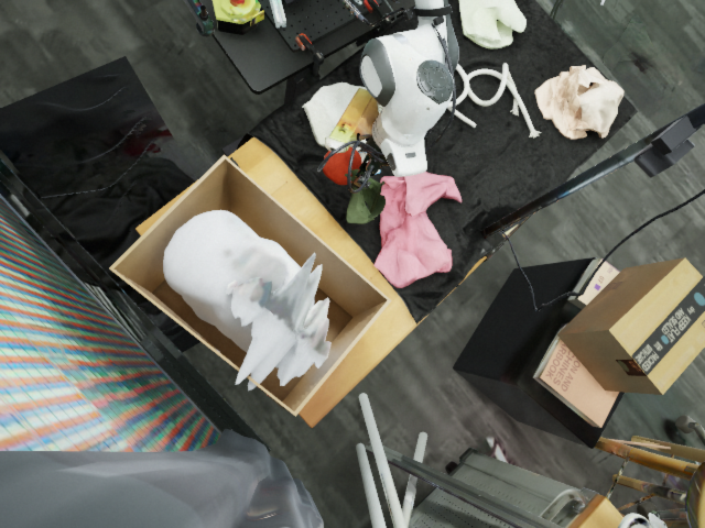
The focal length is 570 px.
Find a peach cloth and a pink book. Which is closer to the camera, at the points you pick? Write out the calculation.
Peach cloth: pixel (564, 98), depth: about 148.5 cm
Pink book: pixel (565, 382), depth: about 172.7 cm
Comparison: 148.5 < 172.7
Closer: peach cloth
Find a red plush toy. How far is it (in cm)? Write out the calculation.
Pixel: (370, 195)
Opposite edges: (361, 224), (374, 180)
Size in the image = sqrt((374 - 361)^2 + (224 - 180)^2) = 46 px
Actual size: about 9.8 cm
Distance from the camera = focal length * actual size / size in the image = 570 * 9.8 / 46 = 121.4 cm
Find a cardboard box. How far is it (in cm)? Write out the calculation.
Pixel: (637, 340)
Opposite edges: (594, 379), (701, 275)
Size in the image = sqrt((701 - 594)^2 + (379 - 275)^2) = 149 px
Actual size: about 41.6 cm
Distance from the camera = focal length * actual size / size in the image = 570 * 41.6 / 149 = 159.1 cm
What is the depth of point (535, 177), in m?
1.46
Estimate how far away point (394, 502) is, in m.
1.57
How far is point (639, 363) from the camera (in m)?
1.49
